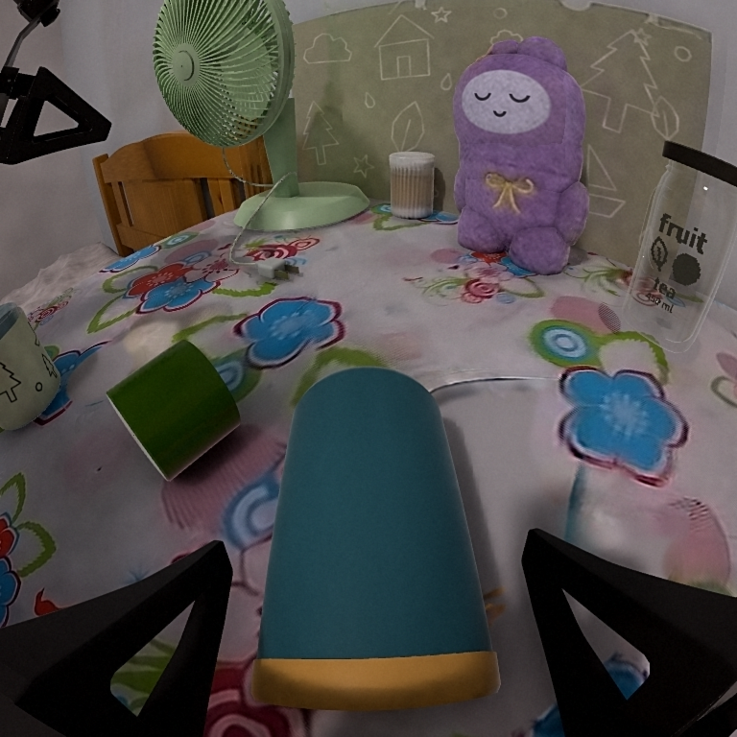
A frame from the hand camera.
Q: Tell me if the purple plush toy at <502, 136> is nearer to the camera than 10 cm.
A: Nope
